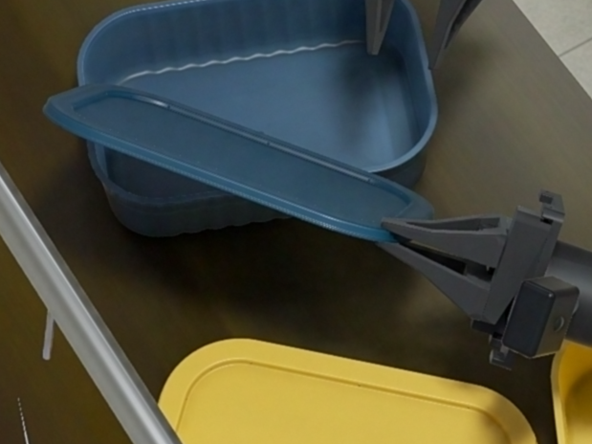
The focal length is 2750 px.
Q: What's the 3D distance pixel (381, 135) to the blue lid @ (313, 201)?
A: About 27 centimetres.
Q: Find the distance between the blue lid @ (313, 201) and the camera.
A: 170 centimetres or so.
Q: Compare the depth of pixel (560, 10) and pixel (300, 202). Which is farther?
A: Pixel (560, 10) is the farther one.
